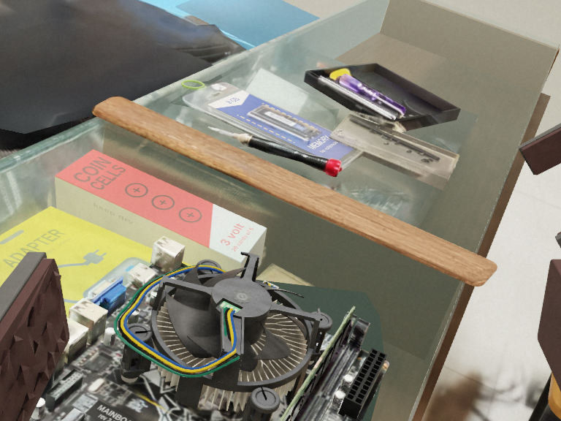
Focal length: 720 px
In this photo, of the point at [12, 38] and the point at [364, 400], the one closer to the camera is the point at [364, 400].
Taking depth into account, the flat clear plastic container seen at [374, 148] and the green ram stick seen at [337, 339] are 33.3 cm apart.
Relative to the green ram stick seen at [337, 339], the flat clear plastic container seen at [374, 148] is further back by 29.7 cm.
